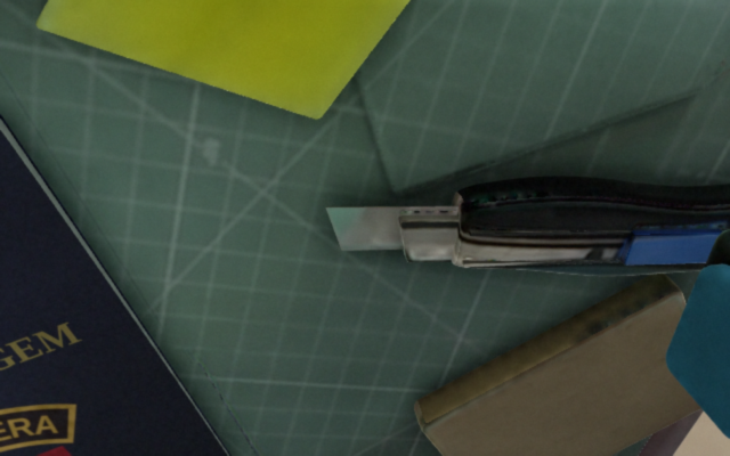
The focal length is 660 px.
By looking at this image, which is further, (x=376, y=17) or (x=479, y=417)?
(x=479, y=417)

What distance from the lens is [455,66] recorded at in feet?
0.603

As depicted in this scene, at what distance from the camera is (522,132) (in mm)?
199

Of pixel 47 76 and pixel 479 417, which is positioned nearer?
pixel 47 76

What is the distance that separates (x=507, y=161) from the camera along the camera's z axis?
203 millimetres

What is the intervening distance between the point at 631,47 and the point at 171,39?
0.418ft

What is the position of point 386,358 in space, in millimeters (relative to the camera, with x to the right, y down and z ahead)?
(8, 47, 236)

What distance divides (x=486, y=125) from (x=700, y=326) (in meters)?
0.106

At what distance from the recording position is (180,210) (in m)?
0.191

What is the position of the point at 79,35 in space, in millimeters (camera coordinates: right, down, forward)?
(-68, -46, 159)

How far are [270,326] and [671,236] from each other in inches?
5.14

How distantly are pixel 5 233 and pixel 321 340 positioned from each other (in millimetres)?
102

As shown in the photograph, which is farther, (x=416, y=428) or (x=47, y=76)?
(x=416, y=428)

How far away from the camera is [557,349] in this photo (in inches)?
9.23

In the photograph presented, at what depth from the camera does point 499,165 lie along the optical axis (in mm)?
203

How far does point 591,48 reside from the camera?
189 millimetres

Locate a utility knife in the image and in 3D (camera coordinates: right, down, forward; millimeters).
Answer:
(682, 226), at (100, -1, 209)

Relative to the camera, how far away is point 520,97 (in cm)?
19.3
